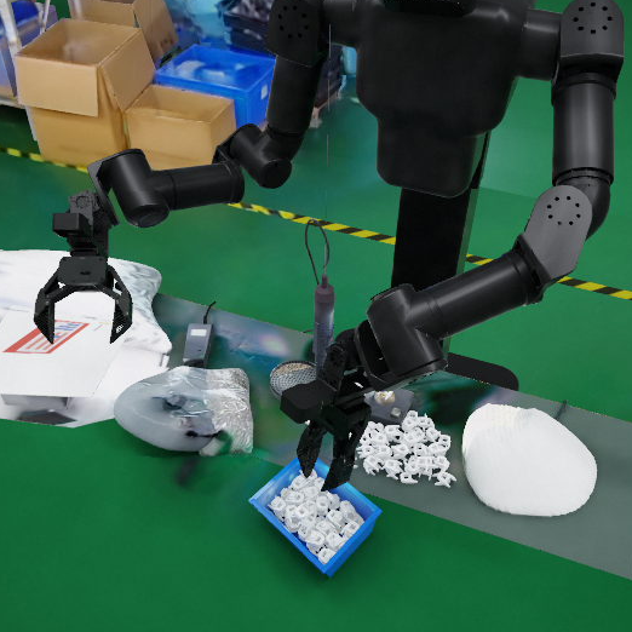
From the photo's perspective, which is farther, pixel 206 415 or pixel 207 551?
pixel 206 415

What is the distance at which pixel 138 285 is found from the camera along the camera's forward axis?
1.639 meters

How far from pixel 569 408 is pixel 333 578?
2.004 ft

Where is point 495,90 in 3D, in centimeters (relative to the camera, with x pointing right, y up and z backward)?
(28.1, 35.3, -109.9)

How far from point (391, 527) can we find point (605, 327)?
73.03 inches

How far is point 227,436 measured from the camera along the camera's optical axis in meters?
1.311

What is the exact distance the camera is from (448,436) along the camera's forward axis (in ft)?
4.430

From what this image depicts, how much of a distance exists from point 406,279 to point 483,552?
687 millimetres

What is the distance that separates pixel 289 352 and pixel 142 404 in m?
0.361

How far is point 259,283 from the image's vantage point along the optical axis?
9.545 ft

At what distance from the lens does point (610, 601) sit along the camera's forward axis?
3.635ft

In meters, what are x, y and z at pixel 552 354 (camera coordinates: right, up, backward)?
(0.886, -0.143, -2.613)

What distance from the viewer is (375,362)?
996 millimetres

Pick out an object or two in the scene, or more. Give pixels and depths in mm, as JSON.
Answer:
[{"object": "dark grey power adapter", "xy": [194, 350], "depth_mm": 1487}, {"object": "blue bin", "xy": [344, 493], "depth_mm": 1202}]

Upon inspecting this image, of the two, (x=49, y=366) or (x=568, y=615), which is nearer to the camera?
(x=568, y=615)

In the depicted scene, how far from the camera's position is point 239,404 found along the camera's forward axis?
1.365m

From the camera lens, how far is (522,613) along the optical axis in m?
1.092

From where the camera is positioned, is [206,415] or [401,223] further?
[401,223]
